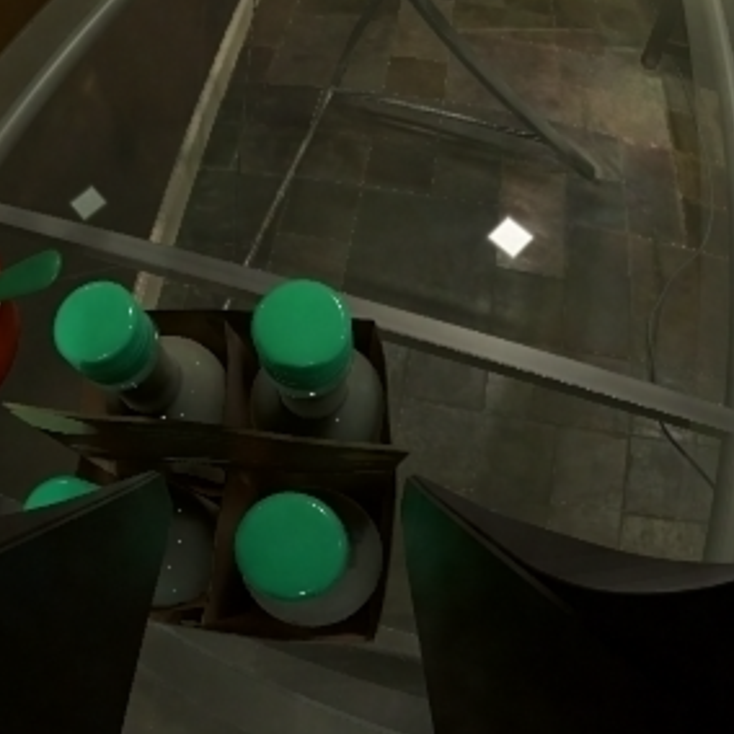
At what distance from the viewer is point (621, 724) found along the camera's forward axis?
0.105 ft

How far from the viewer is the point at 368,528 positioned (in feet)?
0.612

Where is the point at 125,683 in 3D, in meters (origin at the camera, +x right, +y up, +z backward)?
(-0.039, -0.054, -0.084)

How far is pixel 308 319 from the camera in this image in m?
0.145

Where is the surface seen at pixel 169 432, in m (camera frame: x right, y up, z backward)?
(-0.051, -0.017, -0.146)

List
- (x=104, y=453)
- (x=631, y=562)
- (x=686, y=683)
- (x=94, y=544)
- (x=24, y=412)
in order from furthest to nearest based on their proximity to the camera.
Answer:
1. (x=104, y=453)
2. (x=24, y=412)
3. (x=94, y=544)
4. (x=631, y=562)
5. (x=686, y=683)

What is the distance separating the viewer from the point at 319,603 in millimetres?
172

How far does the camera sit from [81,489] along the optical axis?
0.422ft

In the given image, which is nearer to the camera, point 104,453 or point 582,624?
point 582,624

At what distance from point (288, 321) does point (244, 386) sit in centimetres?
8.9

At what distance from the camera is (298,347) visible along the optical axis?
14.2cm

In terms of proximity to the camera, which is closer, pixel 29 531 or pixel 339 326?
pixel 29 531

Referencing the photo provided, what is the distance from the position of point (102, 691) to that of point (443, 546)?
0.183 feet

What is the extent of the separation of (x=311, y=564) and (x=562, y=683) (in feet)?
0.294

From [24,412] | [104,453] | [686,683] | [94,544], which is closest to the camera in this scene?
[686,683]

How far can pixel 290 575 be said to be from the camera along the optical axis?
124 mm

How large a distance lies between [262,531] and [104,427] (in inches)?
2.10

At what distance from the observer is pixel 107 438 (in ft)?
0.516

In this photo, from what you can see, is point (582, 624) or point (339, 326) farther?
point (339, 326)

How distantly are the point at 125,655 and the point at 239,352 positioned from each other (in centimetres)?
14.7

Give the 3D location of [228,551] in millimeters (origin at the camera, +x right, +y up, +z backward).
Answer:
(-48, -66, -198)

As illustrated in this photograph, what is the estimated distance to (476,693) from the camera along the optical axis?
0.064 meters
